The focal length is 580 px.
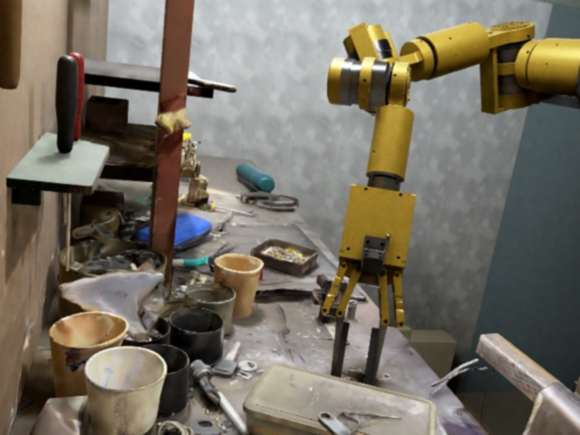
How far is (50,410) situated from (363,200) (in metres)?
0.411

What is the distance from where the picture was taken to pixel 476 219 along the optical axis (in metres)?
2.363

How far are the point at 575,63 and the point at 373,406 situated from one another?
0.735 m

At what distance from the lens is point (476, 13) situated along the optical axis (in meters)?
2.097

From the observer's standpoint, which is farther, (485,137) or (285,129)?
(485,137)

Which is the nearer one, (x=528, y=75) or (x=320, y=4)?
(x=528, y=75)

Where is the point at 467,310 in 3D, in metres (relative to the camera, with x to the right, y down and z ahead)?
(0.773, 0.405, 2.490)

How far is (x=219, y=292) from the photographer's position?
2.712ft

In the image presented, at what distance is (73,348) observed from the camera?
0.572 meters

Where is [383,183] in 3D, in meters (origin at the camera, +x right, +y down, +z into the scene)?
(0.118, -0.043, 0.719)

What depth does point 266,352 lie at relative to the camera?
0.759 m

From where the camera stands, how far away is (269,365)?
0.660 m

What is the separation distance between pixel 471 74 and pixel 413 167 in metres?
0.409

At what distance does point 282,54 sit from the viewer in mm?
1976

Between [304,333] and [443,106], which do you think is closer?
[304,333]

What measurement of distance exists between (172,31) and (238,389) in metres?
0.465

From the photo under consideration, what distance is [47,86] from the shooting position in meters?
0.662

